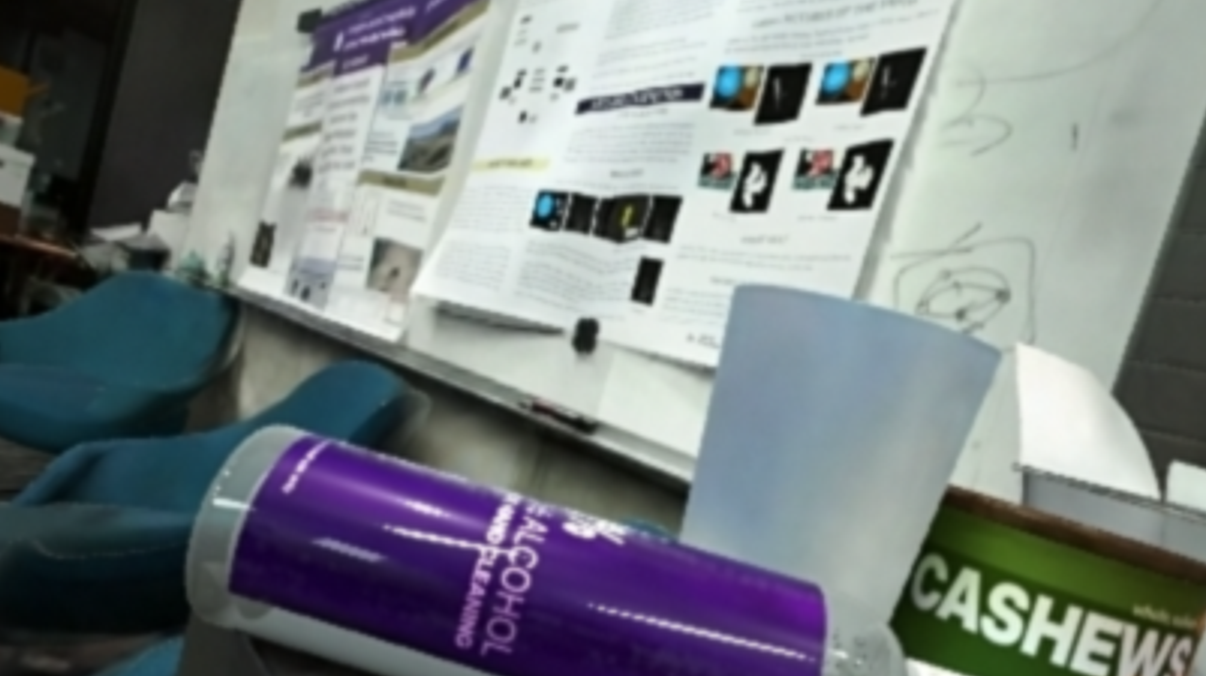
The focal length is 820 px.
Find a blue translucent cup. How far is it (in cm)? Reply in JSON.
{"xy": [840, 380], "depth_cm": 24.1}
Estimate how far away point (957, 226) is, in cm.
88.4
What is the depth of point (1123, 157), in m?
0.768
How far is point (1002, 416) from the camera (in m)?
0.813
